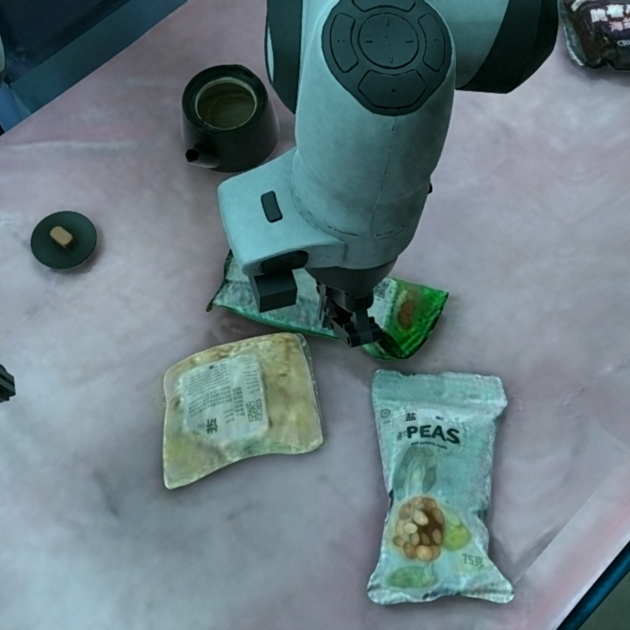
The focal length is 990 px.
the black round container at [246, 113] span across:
92 mm
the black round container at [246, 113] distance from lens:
1002 mm
